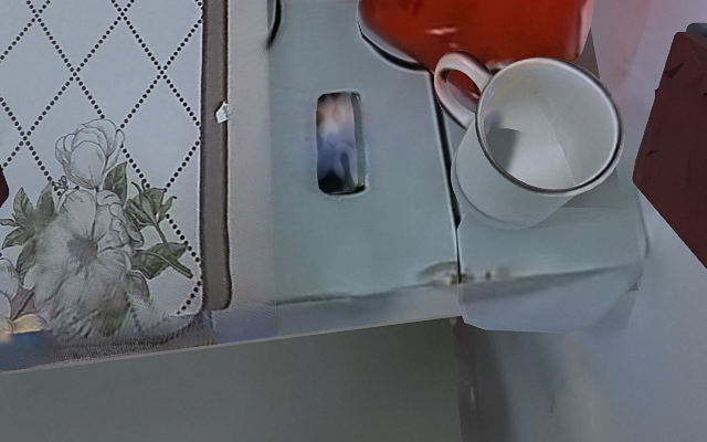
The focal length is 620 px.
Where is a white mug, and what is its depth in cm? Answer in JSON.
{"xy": [561, 113], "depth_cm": 43.2}
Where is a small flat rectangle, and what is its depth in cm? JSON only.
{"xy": [334, 139], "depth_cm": 47.6}
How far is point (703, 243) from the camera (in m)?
0.07
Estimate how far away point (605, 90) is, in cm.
38.5
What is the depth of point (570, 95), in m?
0.41
